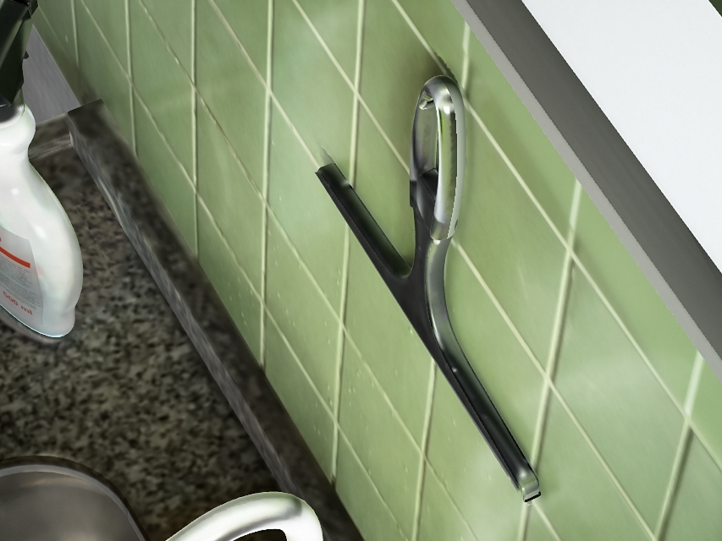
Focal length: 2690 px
The white spray bottle @ 43,296 is at a depth of 5.9 feet.
The white spray bottle @ 43,296 and the black squeegee @ 436,215 sit about 1.7 feet from each other.
The distance of the point at 195,530 from the point at 64,494 is about 1.2 feet.
Comparing the point at 64,494 and the point at 415,145, the more distant object is the point at 64,494.
The picture puts the black squeegee @ 436,215 at a depth of 4.5 feet.
Taking depth into account, the point at 19,182 and the point at 415,145 are 1.6 feet apart.
In terms of distance to the camera, between the point at 19,182 and the point at 441,284 the larger belongs to the point at 19,182.
The direct distance between the point at 49,526 and the point at 427,212 works out to 2.1 feet.
